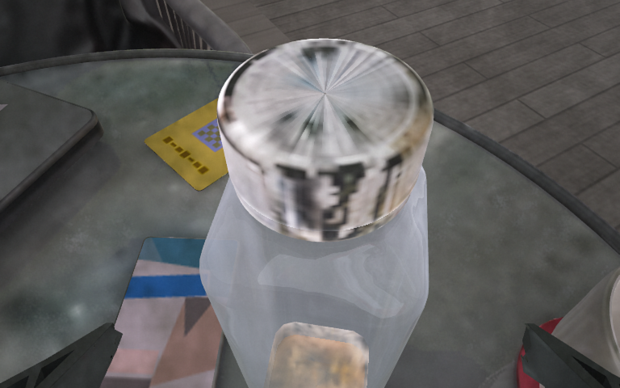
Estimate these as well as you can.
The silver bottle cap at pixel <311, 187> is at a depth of 6.0 centimetres.
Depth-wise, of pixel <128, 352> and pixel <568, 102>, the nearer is pixel <128, 352>.
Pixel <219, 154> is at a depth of 32.5 centimetres.
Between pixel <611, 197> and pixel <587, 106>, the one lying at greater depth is pixel <587, 106>.
